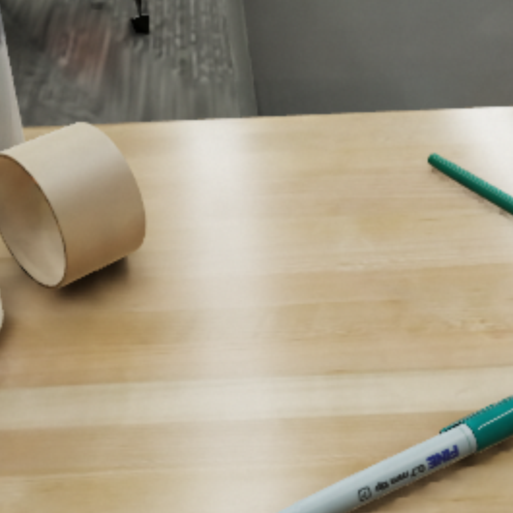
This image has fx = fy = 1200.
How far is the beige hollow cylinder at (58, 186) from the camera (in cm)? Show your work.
True size ~ 6.2 cm
Opposite edges: (36, 138), (96, 270)
Size in pixels = sqrt((96 - 36)**2 + (270 - 138)**2) = 145 px
Distance from the camera = focal length * true size / size in pixels = 1200 * 6.2 / 145 = 51.3 cm
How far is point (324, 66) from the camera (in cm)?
205.6
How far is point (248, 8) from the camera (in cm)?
210.9
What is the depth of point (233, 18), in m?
2.134
